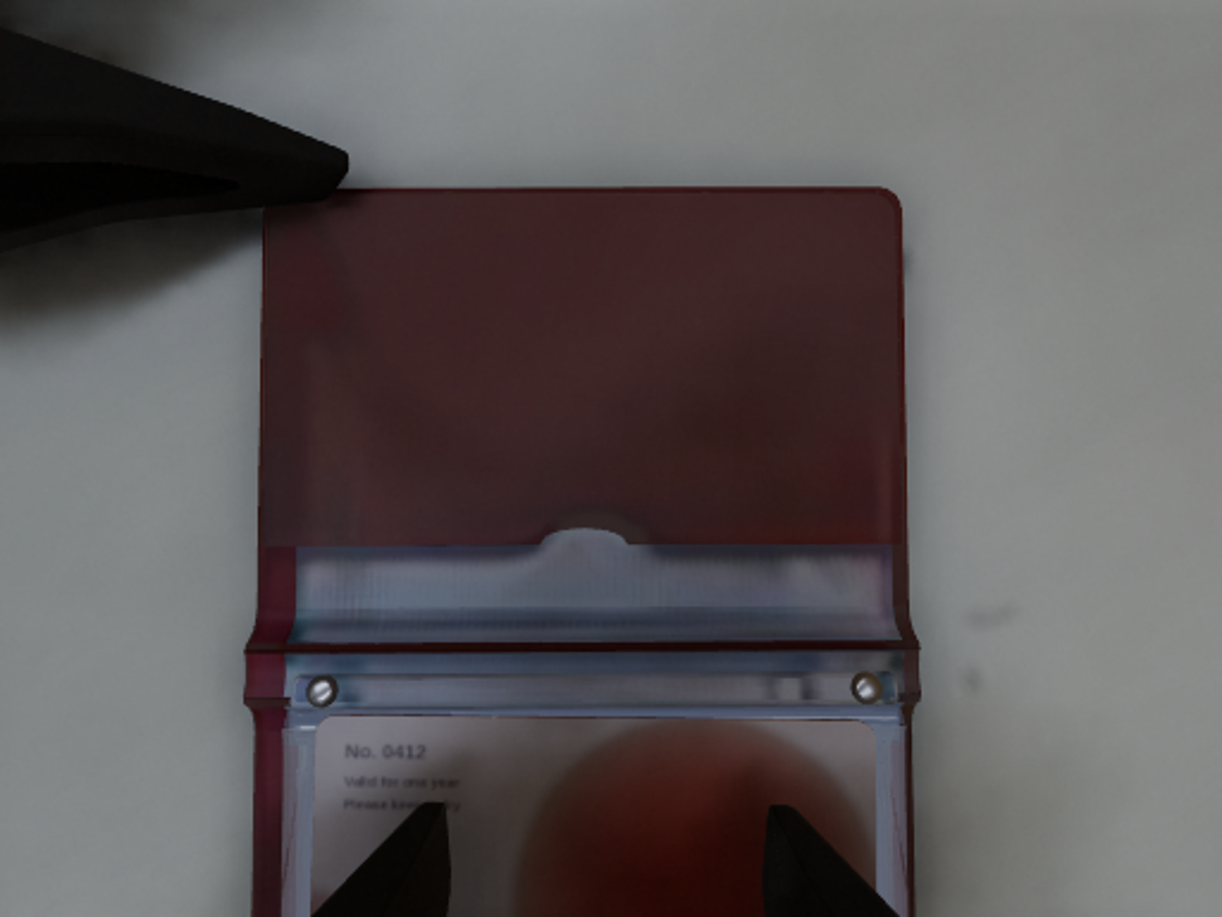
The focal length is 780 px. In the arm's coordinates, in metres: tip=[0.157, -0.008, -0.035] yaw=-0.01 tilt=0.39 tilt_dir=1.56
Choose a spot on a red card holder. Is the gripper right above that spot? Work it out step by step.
Red card holder: pixel (552, 380)
Where the gripper would land: (606, 792)
Gap right in the picture ≈ -0.009 m
Gap up in the picture ≈ 0.064 m
Picture right, in the arm's axes = (cos(yaw), sin(yaw)) = (cos(-0.01), sin(-0.01)) = (1.000, -0.010)
Picture up, in the arm's axes = (-sin(yaw), cos(yaw)) = (0.010, 1.000)
Move = gap right × picture right + gap up × picture up = -0.009 × (1.000, -0.010) + 0.064 × (0.010, 1.000) = (-0.008, 0.064) m
Target = tip + move = (0.157, -0.008) + (-0.008, 0.064) = (0.149, 0.056) m
Length of the move = √((-0.008)² + 0.064²) = 0.064 m
Lined up (within 0.02 m)? 0.064 ≥ 0.02, so no
